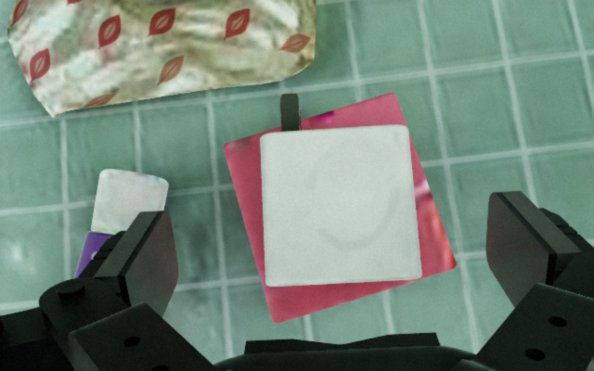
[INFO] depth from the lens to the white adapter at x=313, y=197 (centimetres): 18
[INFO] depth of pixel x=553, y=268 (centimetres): 11
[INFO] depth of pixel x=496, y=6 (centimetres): 29
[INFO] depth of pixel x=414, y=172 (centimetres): 20
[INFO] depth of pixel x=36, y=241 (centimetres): 28
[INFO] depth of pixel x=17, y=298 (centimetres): 28
